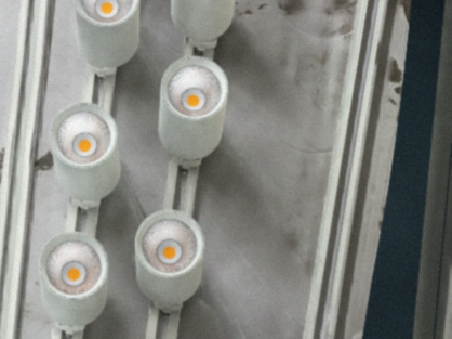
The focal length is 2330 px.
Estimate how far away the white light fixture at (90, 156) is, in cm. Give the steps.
Physical span ~ 7.7 cm
Edges: (54, 164), (118, 151)
Span in the image = sqrt((118 - 54)**2 + (164 - 151)**2) = 65 px
Depth = focal length * physical span / span in the image = 2330 * 7.7 / 65 = 276.0 cm
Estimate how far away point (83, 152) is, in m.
2.626
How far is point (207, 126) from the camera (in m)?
2.620
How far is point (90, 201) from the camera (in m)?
2.732
